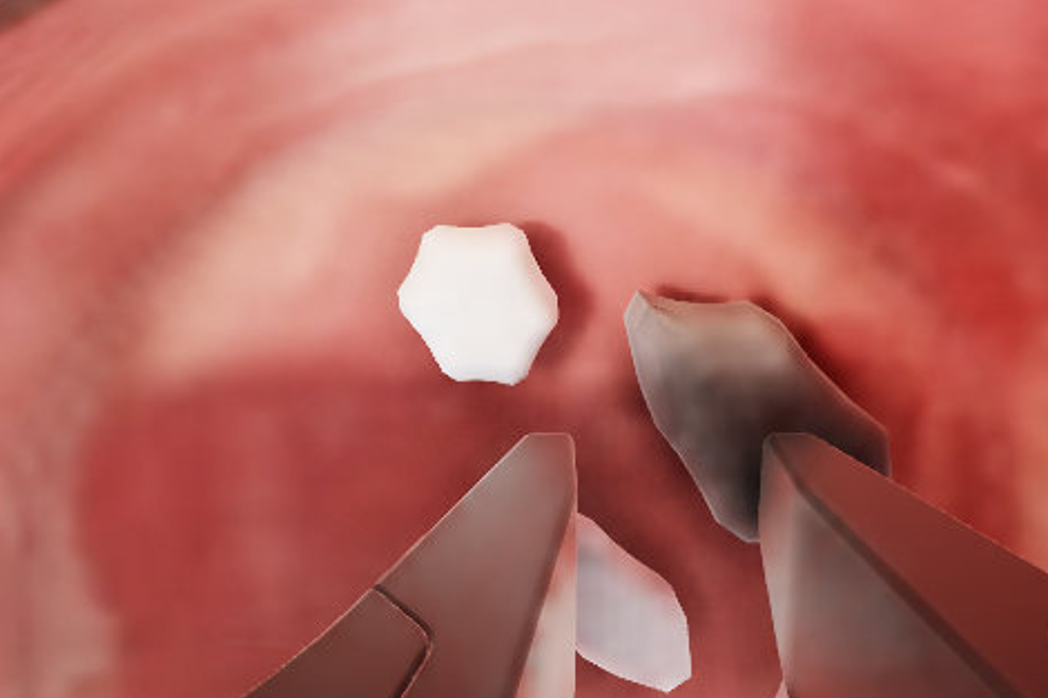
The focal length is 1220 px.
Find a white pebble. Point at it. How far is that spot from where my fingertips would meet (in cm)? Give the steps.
Where the fingertips would meet: pixel (665, 490), depth ≈ 11.0 cm
White pebble: pixel (467, 328), depth ≈ 10.4 cm
Forward = object depth - fingertip depth = 10.4 - 11.0 = -0.6 cm
Right of the fingertips ≈ -1.7 cm
Down from the fingertips ≈ -1.5 cm
Straight-line distance = √(forward² + right² + down²) = √((-0.6)² + (-1.7)² + (-1.5)²) = 2.3 cm
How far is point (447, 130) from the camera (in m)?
0.11
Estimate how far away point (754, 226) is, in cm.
11.6
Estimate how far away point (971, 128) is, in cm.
10.1
